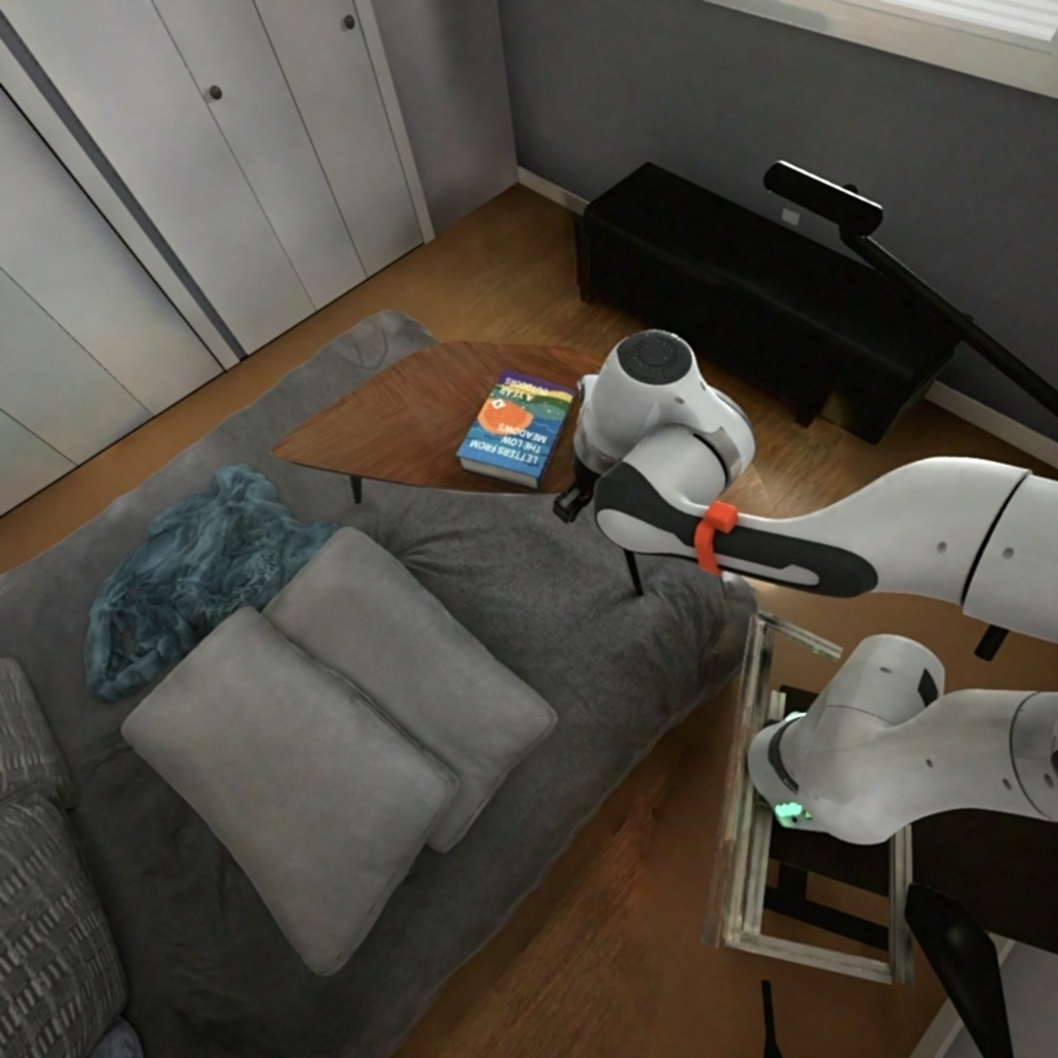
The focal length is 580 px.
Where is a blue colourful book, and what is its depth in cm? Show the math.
Position in the image: (523, 441)
Edges: (478, 414), (555, 445)
Size in pixels = √((555 - 478)² + (445 - 414)²) = 83 px
Real size ≈ 16.8 cm
Distance from the camera = focal length · real size / size in pixels = 580 · 16.8 / 83 = 117.4 cm
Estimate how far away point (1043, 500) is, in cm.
38.1
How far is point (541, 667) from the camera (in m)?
1.381
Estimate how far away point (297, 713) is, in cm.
113.1
